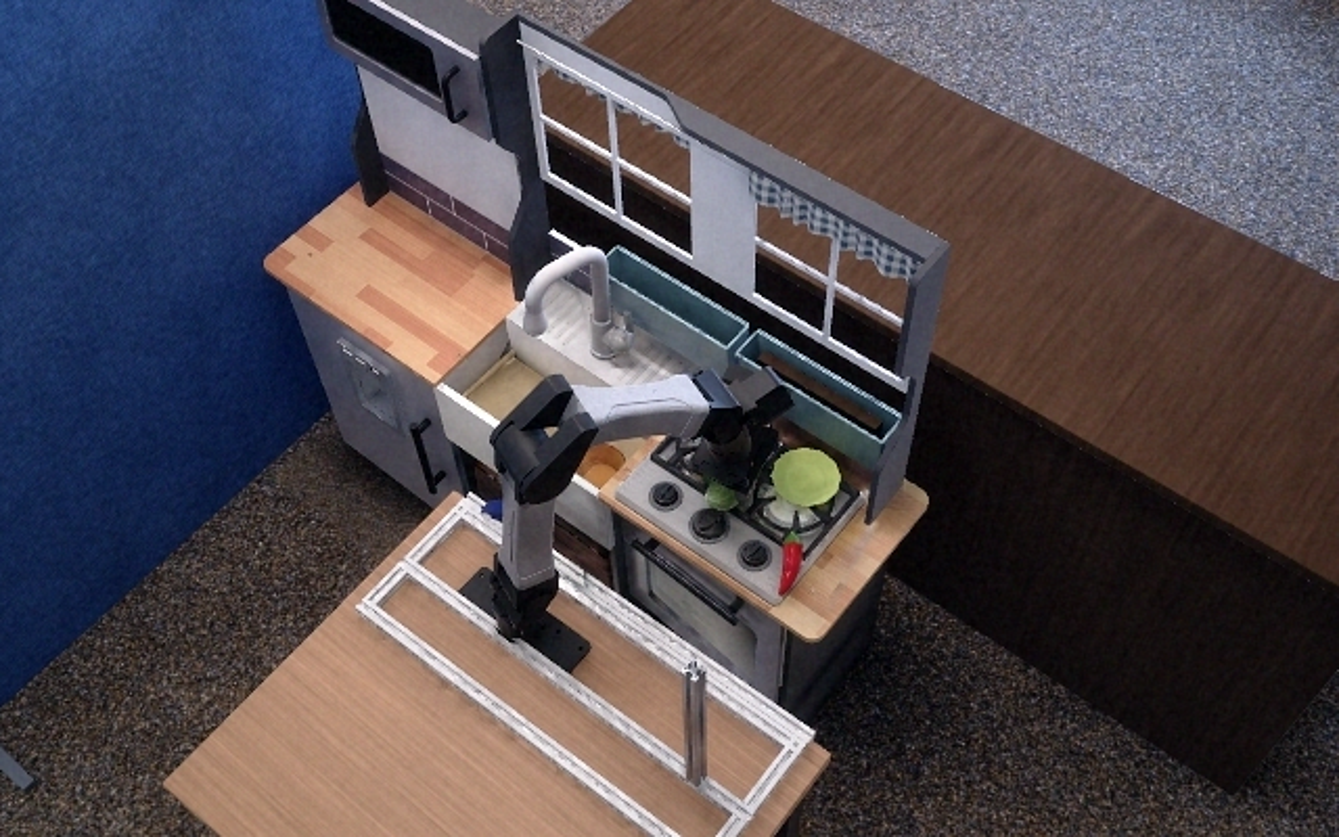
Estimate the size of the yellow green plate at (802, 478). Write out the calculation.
True span ≈ 9.6 cm
Edges: (772, 477), (840, 477)
Apparent span = 840 − 772 = 68 px
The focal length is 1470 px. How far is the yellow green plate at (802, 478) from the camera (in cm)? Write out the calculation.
Depth = focal length × true span ÷ apparent span = 1470 × 9.6 ÷ 68 = 207.5 cm
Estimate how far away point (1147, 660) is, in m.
2.27
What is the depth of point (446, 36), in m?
1.95
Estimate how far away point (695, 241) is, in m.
2.02
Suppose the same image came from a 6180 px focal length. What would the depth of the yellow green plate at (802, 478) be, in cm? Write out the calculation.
Depth = focal length × true span ÷ apparent span = 6180 × 9.6 ÷ 68 = 872.5 cm
